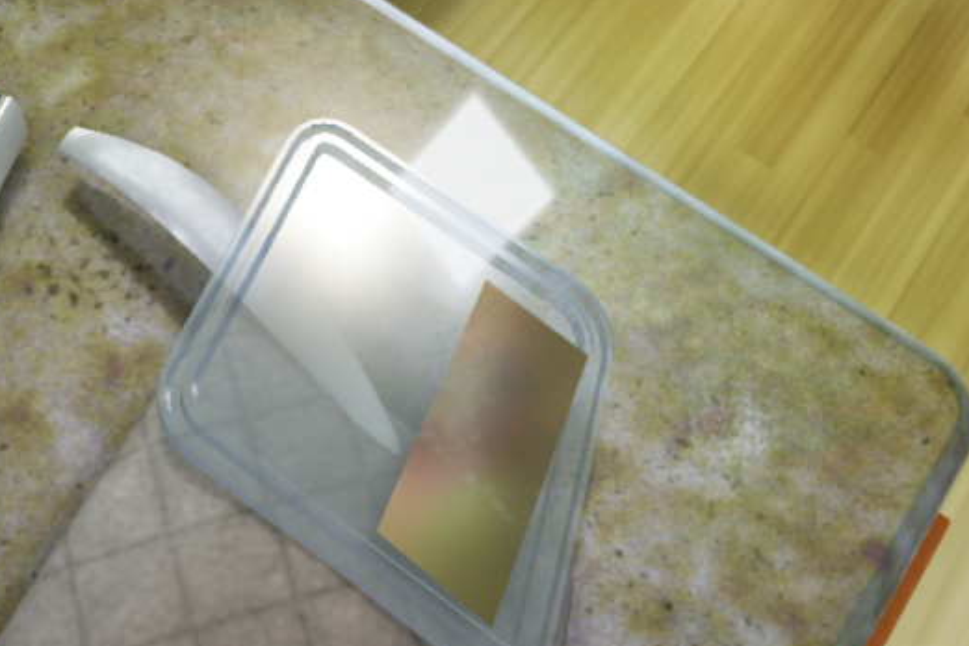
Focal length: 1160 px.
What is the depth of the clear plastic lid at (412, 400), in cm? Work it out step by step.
Real size ≈ 13.6 cm
Endpoints: (215, 267), (580, 515)
Apparent size = √((580 - 215)² + (515 - 267)²) = 441 px
Depth = focal length × real size / apparent size = 1160 × 13.6 / 441 = 35.8 cm
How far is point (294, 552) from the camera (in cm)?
33.6
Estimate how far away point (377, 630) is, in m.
0.331
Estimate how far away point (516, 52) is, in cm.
158.0
